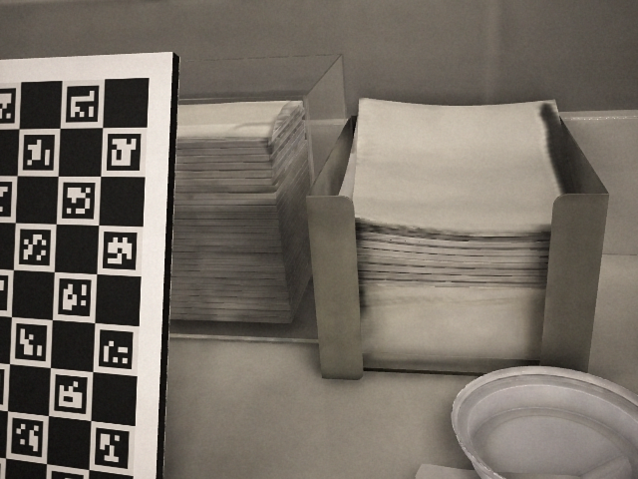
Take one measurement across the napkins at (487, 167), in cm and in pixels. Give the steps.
Real span: about 12.3 cm
Opposite edges: (355, 165), (569, 169)
Span in pixels = sqrt((569 - 355)^2 + (169 - 165)^2) = 214 px
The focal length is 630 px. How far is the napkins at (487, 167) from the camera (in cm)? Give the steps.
Distance from the camera = focal length * real span / span in pixels = 630 * 12.3 / 214 = 36.2 cm
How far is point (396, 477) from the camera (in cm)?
28.9
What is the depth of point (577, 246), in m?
0.299
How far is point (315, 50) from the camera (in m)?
0.466
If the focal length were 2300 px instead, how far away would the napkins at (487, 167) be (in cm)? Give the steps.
Distance from the camera = focal length * real span / span in pixels = 2300 * 12.3 / 214 = 132.2 cm
